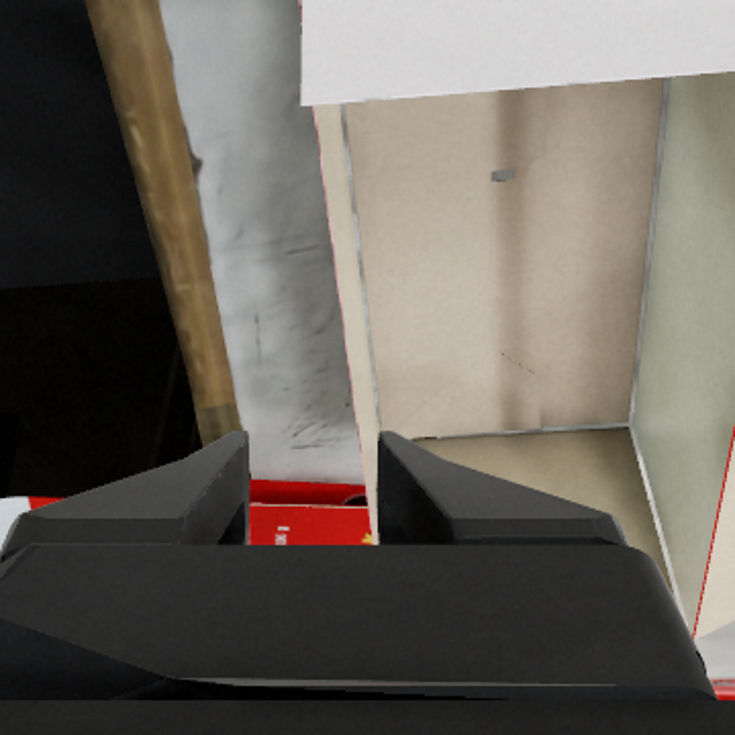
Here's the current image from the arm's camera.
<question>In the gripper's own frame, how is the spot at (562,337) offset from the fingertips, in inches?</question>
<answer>The hand-frame displacement from the fingertips to the spot at (562,337) is 3.3 inches to the right, 2.1 inches down and 6.9 inches forward.</answer>
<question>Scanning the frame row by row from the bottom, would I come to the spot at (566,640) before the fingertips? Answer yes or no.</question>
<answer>Yes.</answer>
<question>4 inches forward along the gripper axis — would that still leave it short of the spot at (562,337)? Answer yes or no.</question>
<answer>Yes</answer>
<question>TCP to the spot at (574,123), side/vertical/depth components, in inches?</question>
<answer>The gripper-frame move from the fingertips to the spot at (574,123) is 3.0 inches to the right, 1.0 inches up and 5.9 inches forward.</answer>
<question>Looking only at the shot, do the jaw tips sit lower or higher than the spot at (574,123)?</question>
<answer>The jaw tips are lower in the shot.</answer>
